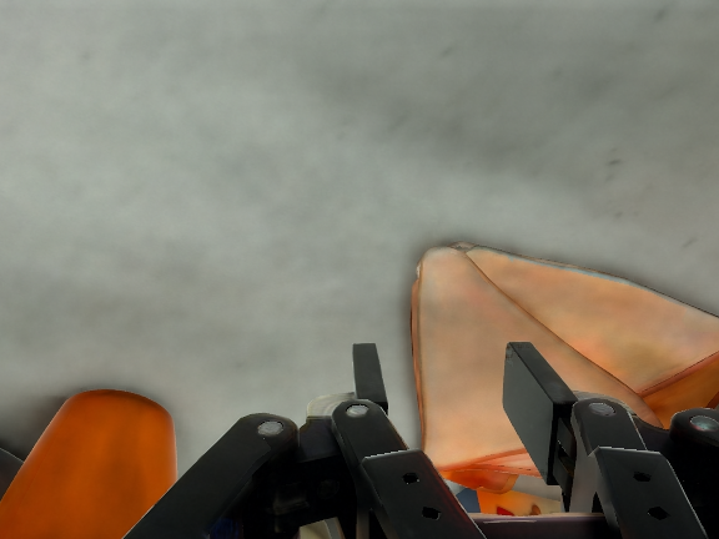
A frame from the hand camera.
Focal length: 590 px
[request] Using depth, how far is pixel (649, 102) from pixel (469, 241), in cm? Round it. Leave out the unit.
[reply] 7
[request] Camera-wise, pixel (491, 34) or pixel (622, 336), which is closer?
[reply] pixel (491, 34)
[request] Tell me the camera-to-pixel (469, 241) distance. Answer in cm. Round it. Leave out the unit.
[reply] 20
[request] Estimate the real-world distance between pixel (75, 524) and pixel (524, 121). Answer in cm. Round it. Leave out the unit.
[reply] 20
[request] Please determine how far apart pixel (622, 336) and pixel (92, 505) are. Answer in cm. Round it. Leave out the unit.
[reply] 21
